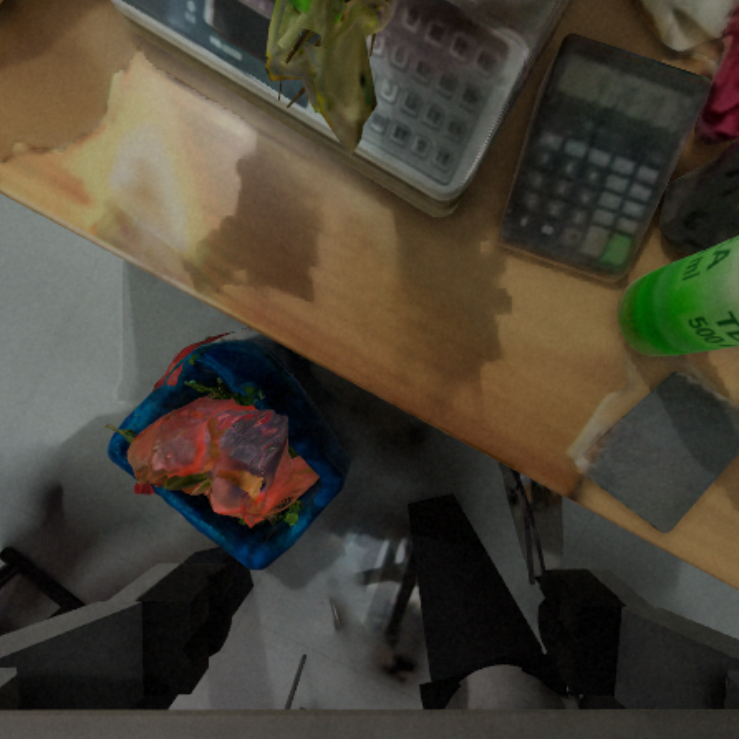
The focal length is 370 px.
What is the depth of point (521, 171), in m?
0.310
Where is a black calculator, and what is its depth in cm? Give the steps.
Position in the image: (602, 212)
Opposite edges: (525, 135), (667, 183)
Span in pixels = √((667 - 525)² + (183 - 135)²) = 150 px
Physical span ≈ 12.5 cm
Distance = focal length · physical span / span in pixels = 370 · 12.5 / 150 = 30.8 cm
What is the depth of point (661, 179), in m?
0.307
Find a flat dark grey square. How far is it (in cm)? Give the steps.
Position in the image: (623, 461)
Opposite edges: (619, 500), (714, 391)
Span in pixels = √((714 - 619)² + (500 - 391)²) = 145 px
Physical span ≈ 13.4 cm
Distance = focal length · physical span / span in pixels = 370 · 13.4 / 145 = 34.2 cm
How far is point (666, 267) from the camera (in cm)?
29.1
